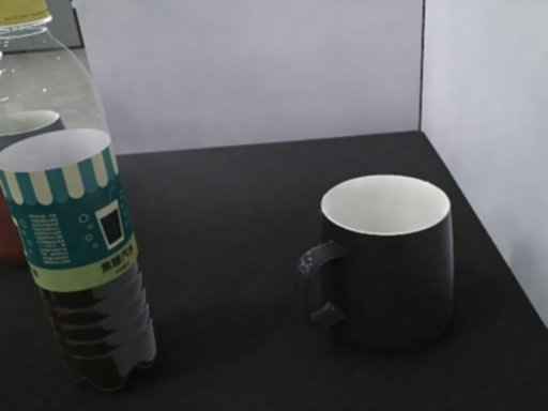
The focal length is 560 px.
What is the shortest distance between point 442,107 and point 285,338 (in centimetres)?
34.5

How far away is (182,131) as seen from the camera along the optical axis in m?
0.750

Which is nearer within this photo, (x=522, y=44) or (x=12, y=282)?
(x=522, y=44)

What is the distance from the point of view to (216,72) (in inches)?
27.94

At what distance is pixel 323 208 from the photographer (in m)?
0.363

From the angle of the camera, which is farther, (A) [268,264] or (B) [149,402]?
(A) [268,264]

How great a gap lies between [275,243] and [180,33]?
13.02 inches

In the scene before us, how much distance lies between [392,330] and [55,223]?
211 mm

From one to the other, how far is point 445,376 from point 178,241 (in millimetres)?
271

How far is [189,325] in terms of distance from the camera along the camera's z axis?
1.347ft

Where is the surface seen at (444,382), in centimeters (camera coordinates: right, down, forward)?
(10.4, 10.8, 34.2)

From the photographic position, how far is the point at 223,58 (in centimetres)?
70.1

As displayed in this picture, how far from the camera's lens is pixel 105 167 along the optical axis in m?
0.302

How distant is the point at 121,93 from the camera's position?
731 millimetres

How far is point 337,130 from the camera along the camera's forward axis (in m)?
0.734

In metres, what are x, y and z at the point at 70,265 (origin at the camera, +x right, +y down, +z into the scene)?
(-0.112, 0.033, 0.307)

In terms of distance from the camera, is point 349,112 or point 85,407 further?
point 349,112
